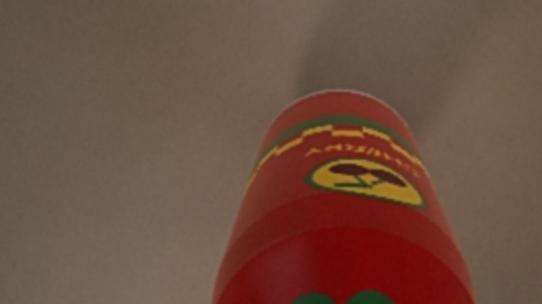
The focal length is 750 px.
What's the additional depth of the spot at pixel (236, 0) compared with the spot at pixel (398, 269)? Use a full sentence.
The spot at pixel (236, 0) sits deeper in the scene than the spot at pixel (398, 269), by 0.158 meters.
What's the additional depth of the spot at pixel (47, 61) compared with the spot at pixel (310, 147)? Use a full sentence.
The spot at pixel (47, 61) sits deeper in the scene than the spot at pixel (310, 147), by 0.109 meters.
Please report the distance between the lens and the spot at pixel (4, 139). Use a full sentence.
Measured from the camera, the spot at pixel (4, 139) is 0.310 meters away.
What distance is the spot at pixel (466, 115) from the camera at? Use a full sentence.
Along the camera's viewing axis, the spot at pixel (466, 115) is 0.296 meters out.
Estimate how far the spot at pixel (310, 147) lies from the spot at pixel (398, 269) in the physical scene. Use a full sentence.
The actual distance between the spot at pixel (398, 269) and the spot at pixel (310, 147) is close to 0.066 meters.
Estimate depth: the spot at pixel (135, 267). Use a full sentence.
The spot at pixel (135, 267) has a depth from the camera of 0.322 meters.
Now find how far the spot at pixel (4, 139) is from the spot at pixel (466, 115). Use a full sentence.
The actual distance between the spot at pixel (466, 115) and the spot at pixel (4, 139) is close to 0.186 meters.
